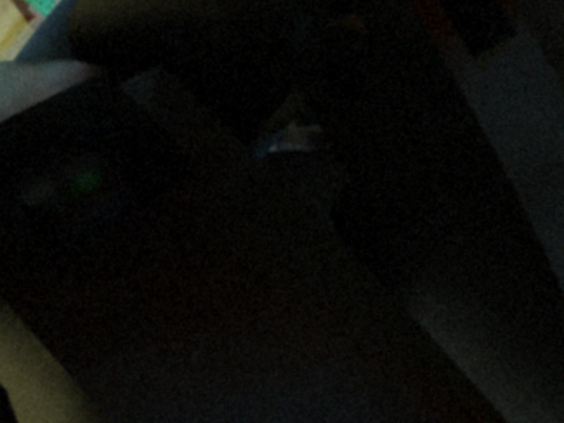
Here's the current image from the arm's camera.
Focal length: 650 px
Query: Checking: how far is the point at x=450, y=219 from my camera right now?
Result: 66 millimetres
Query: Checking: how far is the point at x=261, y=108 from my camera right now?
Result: 74 millimetres
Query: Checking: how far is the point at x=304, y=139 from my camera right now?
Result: 608 millimetres
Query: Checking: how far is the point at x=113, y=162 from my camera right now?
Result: 68 millimetres
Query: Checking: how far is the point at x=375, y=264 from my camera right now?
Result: 74 millimetres
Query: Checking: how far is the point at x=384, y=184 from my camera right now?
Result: 68 millimetres
